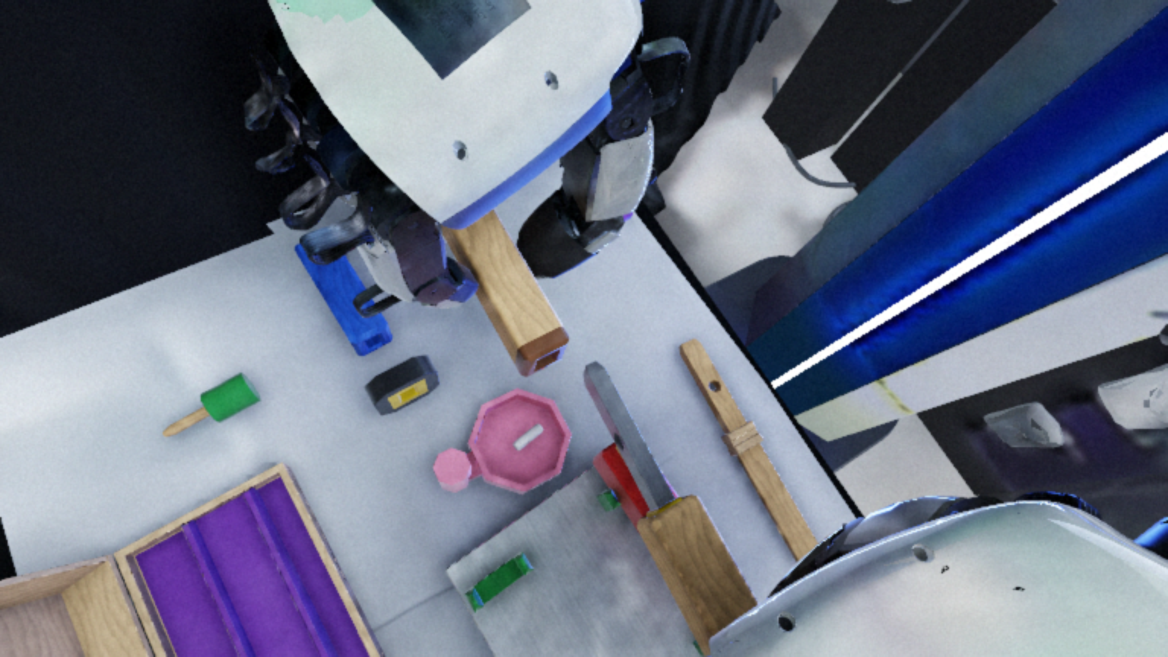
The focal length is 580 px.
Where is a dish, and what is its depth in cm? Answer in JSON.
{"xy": [513, 414], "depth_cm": 35.6}
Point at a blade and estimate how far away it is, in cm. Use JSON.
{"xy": [621, 426], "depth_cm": 23.6}
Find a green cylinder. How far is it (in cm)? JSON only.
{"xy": [242, 390], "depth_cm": 32.1}
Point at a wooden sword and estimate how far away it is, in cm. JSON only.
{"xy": [752, 461], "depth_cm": 36.7}
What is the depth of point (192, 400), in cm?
33.2
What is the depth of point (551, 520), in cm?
31.9
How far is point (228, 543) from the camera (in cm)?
30.0
